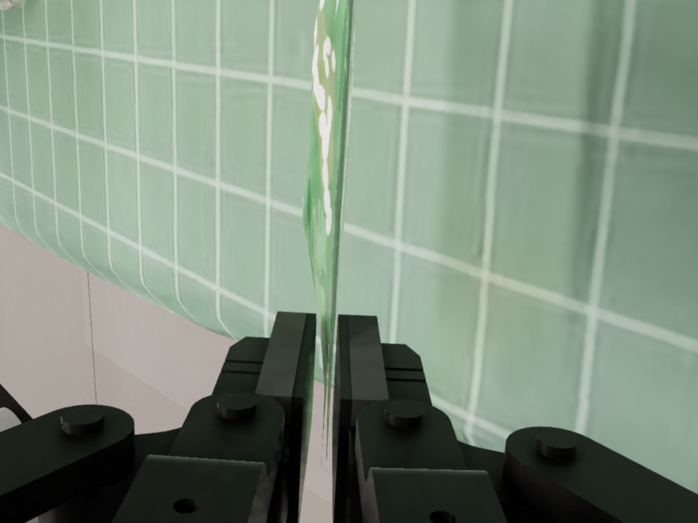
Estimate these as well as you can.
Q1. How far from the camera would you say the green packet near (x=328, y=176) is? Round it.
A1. Roughly 15 centimetres.

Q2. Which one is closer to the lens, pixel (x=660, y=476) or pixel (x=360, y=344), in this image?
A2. Pixel (x=660, y=476) sits closer.

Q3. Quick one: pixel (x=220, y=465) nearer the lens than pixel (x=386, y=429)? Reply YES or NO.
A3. YES

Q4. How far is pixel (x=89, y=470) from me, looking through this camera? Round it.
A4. Approximately 10 centimetres.

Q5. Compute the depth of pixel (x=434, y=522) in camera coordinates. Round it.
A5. The depth is 8 centimetres.

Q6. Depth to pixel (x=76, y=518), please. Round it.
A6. Its depth is about 10 centimetres.

